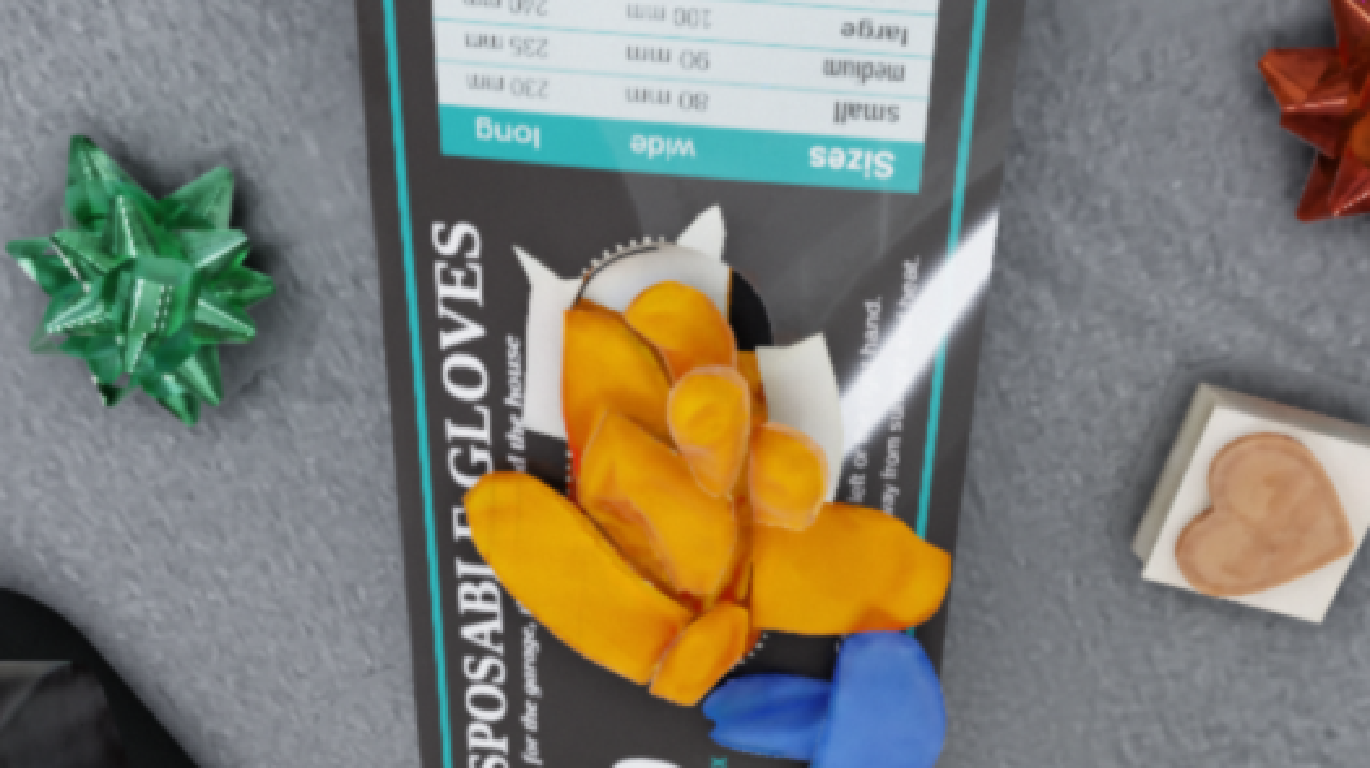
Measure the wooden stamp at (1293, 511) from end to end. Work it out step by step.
Physical span ≈ 5.4 cm
Opposite edges: (1159, 476), (1367, 531)
Apparent span = √((1367 − 1159)² + (531 − 476)²) = 215 px
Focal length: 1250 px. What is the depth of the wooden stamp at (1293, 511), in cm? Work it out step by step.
Depth = focal length × physical span / apparent span = 1250 × 5.4 / 215 = 31.4 cm
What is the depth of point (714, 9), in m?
0.241
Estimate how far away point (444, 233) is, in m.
0.262
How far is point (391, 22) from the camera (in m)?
0.245
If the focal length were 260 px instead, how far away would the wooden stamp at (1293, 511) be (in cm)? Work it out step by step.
Depth = focal length × physical span / apparent span = 260 × 5.4 / 215 = 6.5 cm
